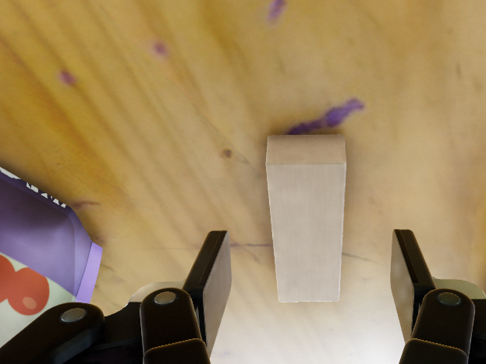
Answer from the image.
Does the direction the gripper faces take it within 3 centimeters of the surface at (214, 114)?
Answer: no
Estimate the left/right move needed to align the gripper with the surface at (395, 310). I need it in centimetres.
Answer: right by 4.0 centimeters
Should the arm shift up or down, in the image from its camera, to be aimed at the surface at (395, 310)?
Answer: down
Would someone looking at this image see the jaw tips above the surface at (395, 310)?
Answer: yes
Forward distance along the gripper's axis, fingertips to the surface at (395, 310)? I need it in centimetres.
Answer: approx. 5.3 centimeters
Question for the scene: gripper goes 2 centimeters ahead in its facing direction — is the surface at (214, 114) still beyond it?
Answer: no
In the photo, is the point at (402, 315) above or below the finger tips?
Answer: below
